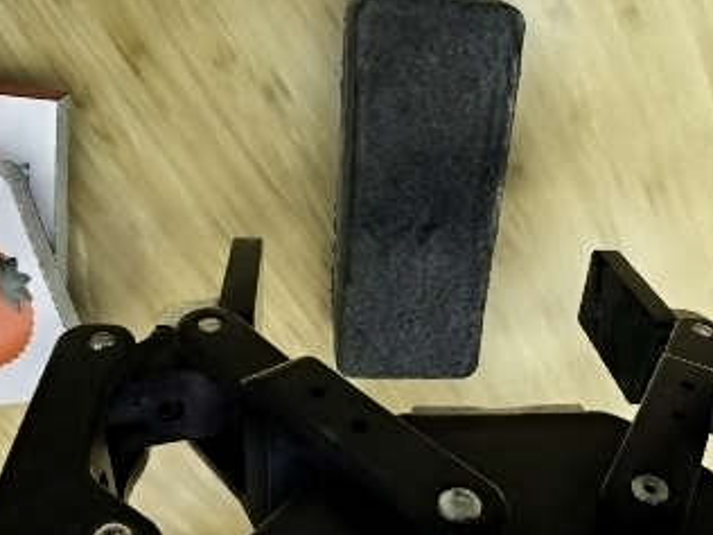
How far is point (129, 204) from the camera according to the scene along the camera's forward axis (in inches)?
8.68

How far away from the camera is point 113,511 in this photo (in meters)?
0.07

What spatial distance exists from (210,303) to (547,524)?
78 millimetres

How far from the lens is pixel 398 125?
0.18 metres

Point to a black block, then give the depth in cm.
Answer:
(418,305), 21.0 cm

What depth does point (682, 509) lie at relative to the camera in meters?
0.07

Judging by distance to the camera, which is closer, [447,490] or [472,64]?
[447,490]

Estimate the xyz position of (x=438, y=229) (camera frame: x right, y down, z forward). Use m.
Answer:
(0.025, -0.011, 0.198)

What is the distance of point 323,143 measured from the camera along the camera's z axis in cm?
21.5

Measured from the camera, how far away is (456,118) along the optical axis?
0.600 ft

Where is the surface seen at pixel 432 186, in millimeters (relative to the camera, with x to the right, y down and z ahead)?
(22, -24, 192)

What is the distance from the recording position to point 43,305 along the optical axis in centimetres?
20.6

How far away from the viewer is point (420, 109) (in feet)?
0.59

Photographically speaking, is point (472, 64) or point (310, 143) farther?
point (310, 143)

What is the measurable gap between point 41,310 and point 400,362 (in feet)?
0.40

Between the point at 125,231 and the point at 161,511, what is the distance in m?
0.15

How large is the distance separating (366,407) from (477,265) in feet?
0.41

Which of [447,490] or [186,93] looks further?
[186,93]
